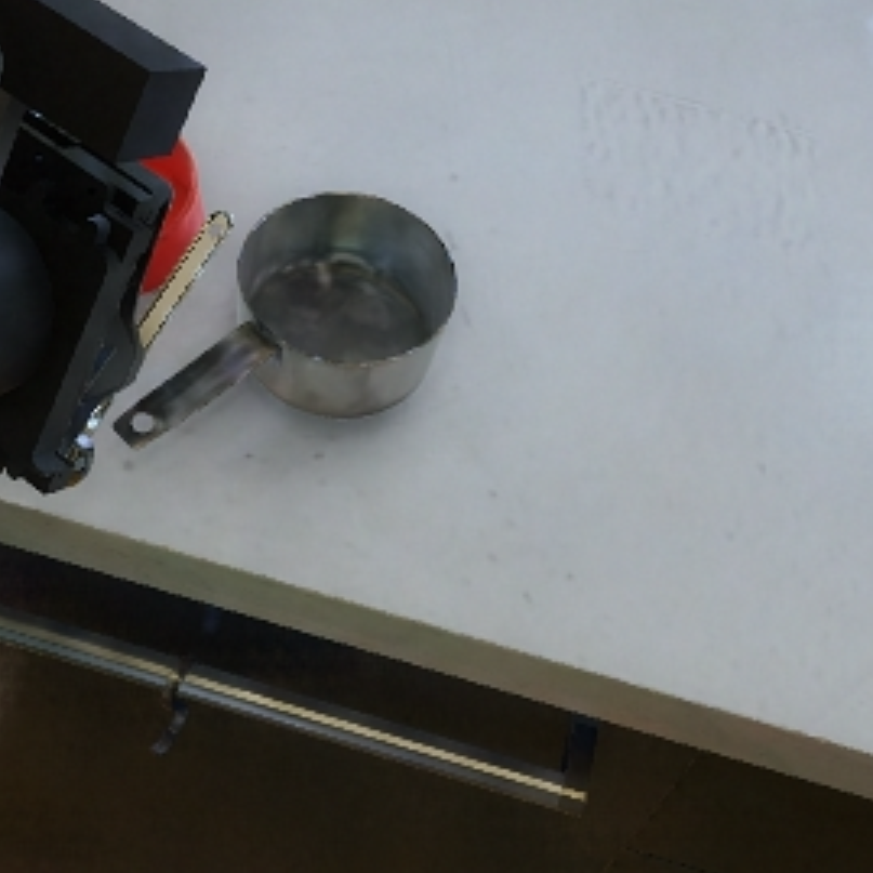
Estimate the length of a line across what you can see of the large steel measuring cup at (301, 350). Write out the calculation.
True size ≈ 7.2 cm
Endpoints: (237, 305), (385, 410)
Size in the image = sqrt((385 - 237)^2 + (410 - 305)^2) = 181 px
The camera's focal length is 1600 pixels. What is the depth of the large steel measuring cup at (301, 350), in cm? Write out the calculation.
Depth = focal length * true size / size in the image = 1600 * 7.2 / 181 = 63.6 cm
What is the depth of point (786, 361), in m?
0.67
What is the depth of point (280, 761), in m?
0.77
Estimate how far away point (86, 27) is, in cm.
38.6
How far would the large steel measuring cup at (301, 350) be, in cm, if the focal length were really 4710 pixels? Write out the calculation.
Depth = focal length * true size / size in the image = 4710 * 7.2 / 181 = 187.4 cm
